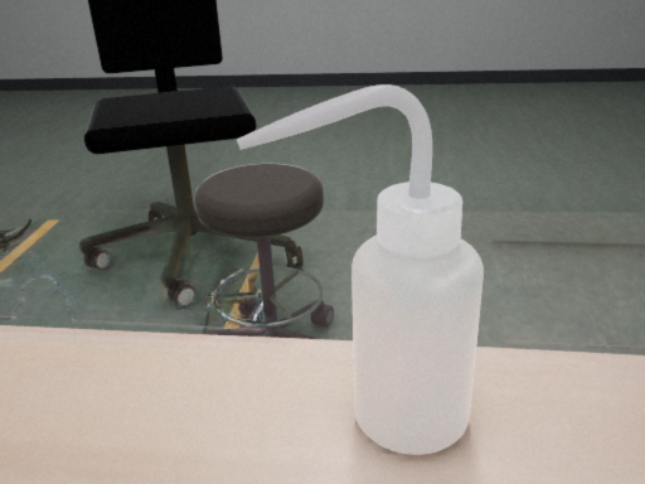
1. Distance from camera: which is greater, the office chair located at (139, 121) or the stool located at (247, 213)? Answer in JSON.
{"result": "office chair"}
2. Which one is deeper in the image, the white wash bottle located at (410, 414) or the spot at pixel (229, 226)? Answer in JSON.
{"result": "spot at pixel (229, 226)"}
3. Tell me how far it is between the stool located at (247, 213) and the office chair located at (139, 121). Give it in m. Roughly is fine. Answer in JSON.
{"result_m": 0.6}
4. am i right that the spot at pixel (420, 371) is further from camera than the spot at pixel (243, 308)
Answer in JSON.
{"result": false}
